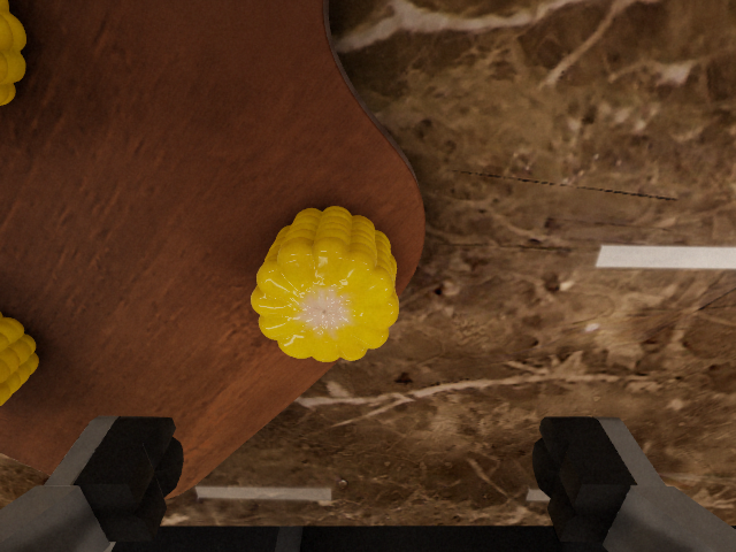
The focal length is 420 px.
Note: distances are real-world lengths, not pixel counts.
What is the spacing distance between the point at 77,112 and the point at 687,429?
1.007 ft

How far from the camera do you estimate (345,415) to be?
8.78 inches

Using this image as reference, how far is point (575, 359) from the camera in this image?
7.95 inches

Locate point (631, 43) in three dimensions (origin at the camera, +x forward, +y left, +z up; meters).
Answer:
(0.136, -0.085, 0.075)

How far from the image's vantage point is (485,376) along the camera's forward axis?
208mm

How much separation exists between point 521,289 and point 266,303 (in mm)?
112

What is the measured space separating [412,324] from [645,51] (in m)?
0.131

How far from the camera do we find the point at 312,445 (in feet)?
0.771

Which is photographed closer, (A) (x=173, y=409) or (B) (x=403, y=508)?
(A) (x=173, y=409)

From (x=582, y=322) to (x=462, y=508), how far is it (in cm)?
14.8

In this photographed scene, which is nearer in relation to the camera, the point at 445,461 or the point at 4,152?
the point at 4,152

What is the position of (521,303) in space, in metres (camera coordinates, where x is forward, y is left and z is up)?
(0.186, -0.068, -0.012)

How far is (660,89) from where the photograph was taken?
0.143 metres

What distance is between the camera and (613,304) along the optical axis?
18.6 centimetres

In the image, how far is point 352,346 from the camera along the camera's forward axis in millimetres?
134

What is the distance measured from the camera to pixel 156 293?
0.543 ft
